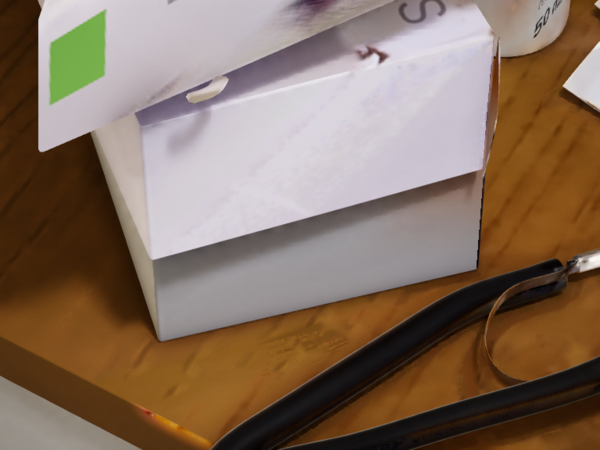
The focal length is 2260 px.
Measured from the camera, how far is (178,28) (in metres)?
0.658

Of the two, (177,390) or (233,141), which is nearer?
(233,141)

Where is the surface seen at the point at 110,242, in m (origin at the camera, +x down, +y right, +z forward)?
(0.006, -0.069, 0.821)

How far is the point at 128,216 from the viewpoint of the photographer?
2.611 feet

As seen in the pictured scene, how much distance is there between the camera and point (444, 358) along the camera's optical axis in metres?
0.783

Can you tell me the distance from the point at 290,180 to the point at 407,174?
0.142 feet

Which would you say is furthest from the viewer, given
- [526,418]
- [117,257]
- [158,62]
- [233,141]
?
[117,257]

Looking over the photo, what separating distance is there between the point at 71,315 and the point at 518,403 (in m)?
0.168

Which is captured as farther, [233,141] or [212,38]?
[233,141]

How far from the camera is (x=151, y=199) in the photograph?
2.341ft

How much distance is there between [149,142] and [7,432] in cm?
19.1

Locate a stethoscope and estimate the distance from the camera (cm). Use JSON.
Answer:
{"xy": [283, 418], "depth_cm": 74.7}

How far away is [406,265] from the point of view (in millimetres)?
796

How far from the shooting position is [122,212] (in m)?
0.811

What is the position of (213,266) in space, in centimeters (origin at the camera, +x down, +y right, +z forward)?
(1.4, -2.9, 76.7)

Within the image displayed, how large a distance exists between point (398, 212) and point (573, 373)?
86mm

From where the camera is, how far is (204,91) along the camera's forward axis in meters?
0.667

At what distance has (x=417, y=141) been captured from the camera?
29.07 inches
